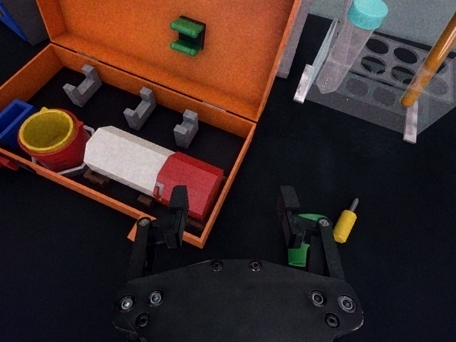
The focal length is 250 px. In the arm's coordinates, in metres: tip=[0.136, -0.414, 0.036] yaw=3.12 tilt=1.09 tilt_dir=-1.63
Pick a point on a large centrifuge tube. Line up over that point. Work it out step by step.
Large centrifuge tube: pixel (351, 41)
Going straight down, the gripper lands at: (221, 238)
Gap right in the image ~ 0.128 m
Gap up in the image ~ 0.186 m
Image right, in the arm's axes = (cos(yaw), sin(yaw)) = (cos(3.12), sin(3.12)) = (-1.000, 0.022)
Image up, in the arm's axes = (-sin(yaw), cos(yaw)) = (-0.022, -1.000)
Move = gap right * image right + gap up * image up = 0.128 * (-1.000, 0.022) + 0.186 * (-0.022, -1.000) = (-0.132, -0.183) m
Goal = tip + move = (0.136, -0.414) + (-0.132, -0.183) = (0.004, -0.597) m
Distance to move = sqrt((-0.132)**2 + (-0.183)**2) = 0.226 m
Already lined up (within 0.02 m)? 0.226 >= 0.02, so no
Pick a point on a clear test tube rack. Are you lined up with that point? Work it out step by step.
Clear test tube rack: pixel (357, 89)
Going straight down, the gripper lands at: (221, 238)
Gap right in the image ~ 0.189 m
Gap up in the image ~ 0.206 m
Image right, in the arm's axes = (cos(yaw), sin(yaw)) = (cos(3.12), sin(3.12)) = (-1.000, 0.022)
Image up, in the arm's axes = (-sin(yaw), cos(yaw)) = (-0.022, -1.000)
Move = gap right * image right + gap up * image up = 0.189 * (-1.000, 0.022) + 0.206 * (-0.022, -1.000) = (-0.194, -0.202) m
Goal = tip + move = (0.136, -0.414) + (-0.194, -0.202) = (-0.058, -0.616) m
Distance to move = sqrt((-0.194)**2 + (-0.202)**2) = 0.280 m
Lined up (within 0.02 m)? 0.280 >= 0.02, so no
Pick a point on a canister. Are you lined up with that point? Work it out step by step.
Canister: pixel (114, 152)
Going straight down, the gripper lands at: (221, 238)
Gap right in the image ~ -0.103 m
Gap up in the image ~ 0.067 m
Image right, in the arm's axes = (cos(yaw), sin(yaw)) = (cos(3.12), sin(3.12)) = (-1.000, 0.022)
Image up, in the arm's axes = (-sin(yaw), cos(yaw)) = (-0.022, -1.000)
Move = gap right * image right + gap up * image up = -0.103 * (-1.000, 0.022) + 0.067 * (-0.022, -1.000) = (0.102, -0.069) m
Goal = tip + move = (0.136, -0.414) + (0.102, -0.069) = (0.238, -0.483) m
Distance to move = sqrt(0.102**2 + (-0.069)**2) = 0.123 m
Lined up (within 0.02 m)? 0.123 >= 0.02, so no
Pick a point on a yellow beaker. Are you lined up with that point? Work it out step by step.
Yellow beaker: pixel (32, 133)
Going straight down, the gripper lands at: (221, 238)
Gap right in the image ~ -0.196 m
Gap up in the image ~ 0.096 m
Image right, in the arm's axes = (cos(yaw), sin(yaw)) = (cos(3.12), sin(3.12)) = (-1.000, 0.022)
Image up, in the arm's axes = (-sin(yaw), cos(yaw)) = (-0.022, -1.000)
Move = gap right * image right + gap up * image up = -0.196 * (-1.000, 0.022) + 0.096 * (-0.022, -1.000) = (0.194, -0.100) m
Goal = tip + move = (0.136, -0.414) + (0.194, -0.100) = (0.330, -0.514) m
Distance to move = sqrt(0.194**2 + (-0.100)**2) = 0.218 m
Lined up (within 0.02 m)? 0.218 >= 0.02, so no
